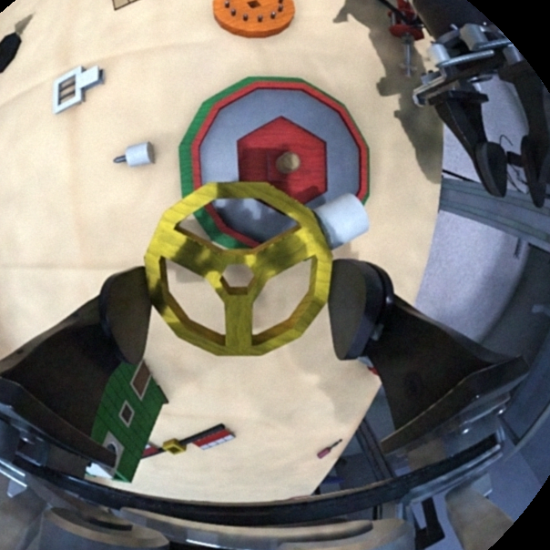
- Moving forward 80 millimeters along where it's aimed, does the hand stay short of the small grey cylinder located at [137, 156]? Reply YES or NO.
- YES.
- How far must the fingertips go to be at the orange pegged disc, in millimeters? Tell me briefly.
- 233 millimeters, roughly.
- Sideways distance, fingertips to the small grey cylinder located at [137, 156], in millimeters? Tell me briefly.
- Roughly 85 millimeters to the left for the small grey cylinder located at [137, 156].
